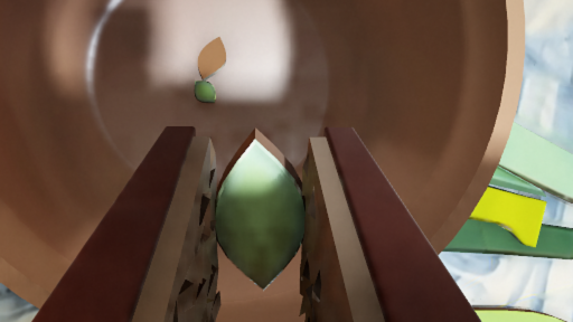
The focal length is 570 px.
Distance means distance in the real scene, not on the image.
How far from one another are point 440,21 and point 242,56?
10.7 centimetres

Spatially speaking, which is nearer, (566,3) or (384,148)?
(384,148)

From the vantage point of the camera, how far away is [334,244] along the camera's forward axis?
0.144 ft

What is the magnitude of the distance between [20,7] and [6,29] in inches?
0.50

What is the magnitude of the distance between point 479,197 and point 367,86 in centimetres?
17.6

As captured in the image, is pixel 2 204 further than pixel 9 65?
No

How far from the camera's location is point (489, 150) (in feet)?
0.306

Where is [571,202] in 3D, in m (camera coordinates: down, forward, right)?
(0.022, 0.293, 0.147)

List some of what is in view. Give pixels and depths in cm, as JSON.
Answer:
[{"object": "brown tile leaf", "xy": [206, 58], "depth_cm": 25.5}, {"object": "yellow-green tile strip", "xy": [499, 209], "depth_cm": 28.5}]

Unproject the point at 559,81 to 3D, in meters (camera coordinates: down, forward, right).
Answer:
(-0.041, 0.292, 0.140)

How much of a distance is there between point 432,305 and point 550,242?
29.3cm

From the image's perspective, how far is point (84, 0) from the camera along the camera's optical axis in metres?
0.248

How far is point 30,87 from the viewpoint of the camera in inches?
9.11

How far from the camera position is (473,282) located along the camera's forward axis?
0.297 meters

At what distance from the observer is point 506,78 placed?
3.63 inches

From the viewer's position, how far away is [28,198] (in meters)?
0.189

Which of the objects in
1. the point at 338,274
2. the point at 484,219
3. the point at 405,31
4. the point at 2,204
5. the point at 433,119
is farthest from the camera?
the point at 484,219

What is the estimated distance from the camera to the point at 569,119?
0.967 ft
